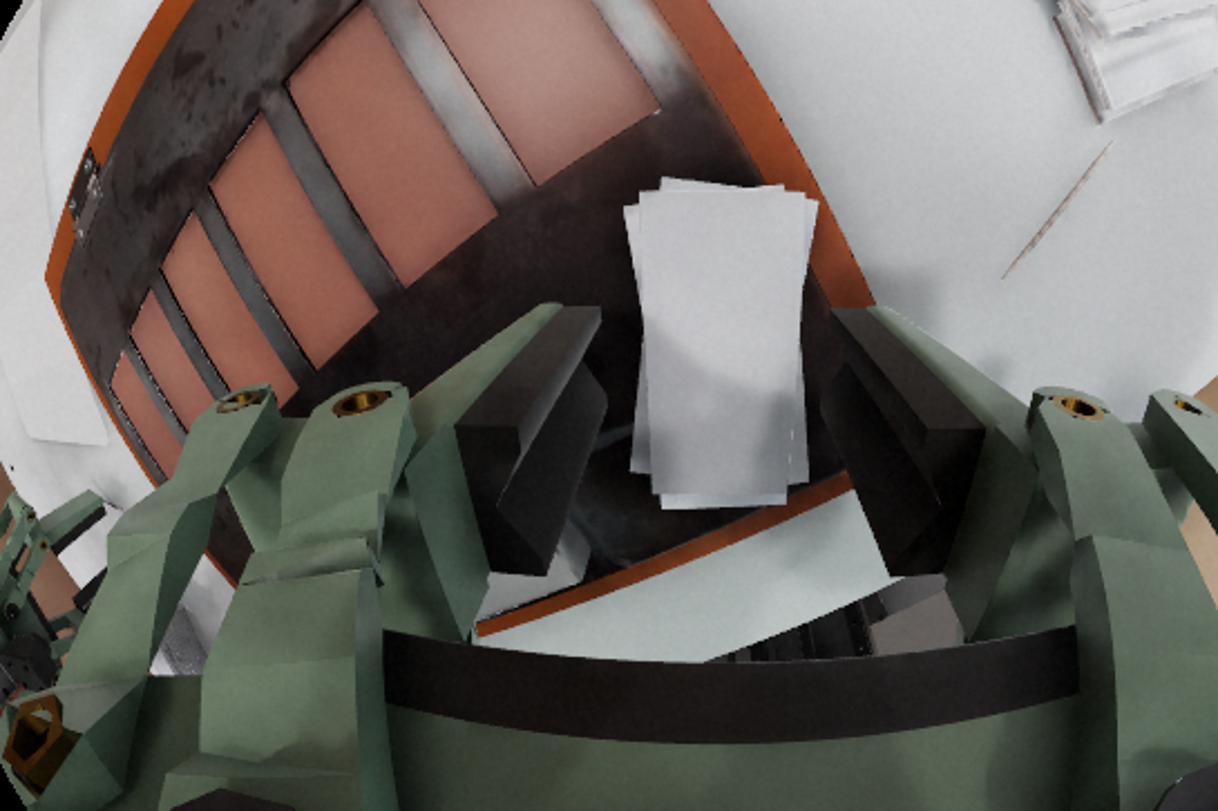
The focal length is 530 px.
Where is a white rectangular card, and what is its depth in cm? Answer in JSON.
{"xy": [711, 367], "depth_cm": 12.1}
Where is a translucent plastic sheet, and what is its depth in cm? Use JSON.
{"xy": [81, 421], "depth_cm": 17.2}
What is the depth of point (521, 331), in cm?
8.1
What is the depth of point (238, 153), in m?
0.110
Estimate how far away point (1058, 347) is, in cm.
14.1
